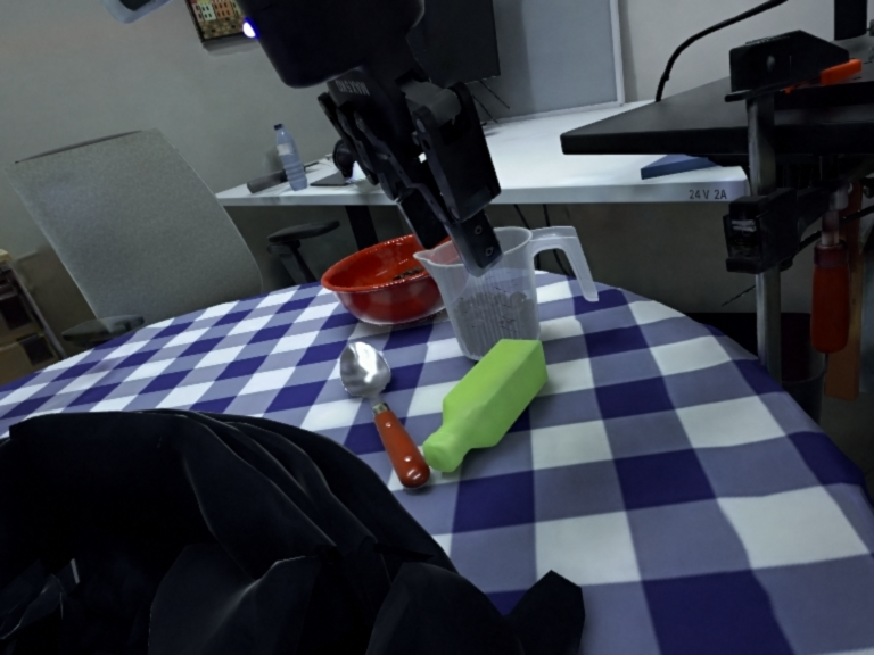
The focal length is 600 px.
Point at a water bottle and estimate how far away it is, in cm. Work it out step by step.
Position in the image: (296, 180)
Opposite edges: (277, 124), (300, 189)
Apparent size = √((300 − 277)² + (189 − 124)²) = 69 px
True size ≈ 17.8 cm
Depth = focal length × true size ÷ apparent size = 600 × 17.8 ÷ 69 = 154.8 cm
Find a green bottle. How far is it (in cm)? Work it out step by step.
Position in the image: (467, 427)
Opposite edges: (460, 380), (509, 427)
Apparent size = √((509 − 460)² + (427 − 380)²) = 68 px
True size ≈ 4.3 cm
Depth = focal length × true size ÷ apparent size = 600 × 4.3 ÷ 68 = 37.9 cm
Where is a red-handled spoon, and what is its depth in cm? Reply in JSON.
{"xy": [365, 379], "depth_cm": 48.9}
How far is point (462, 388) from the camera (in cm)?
37.8
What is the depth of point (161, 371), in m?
0.647
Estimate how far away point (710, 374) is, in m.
0.378
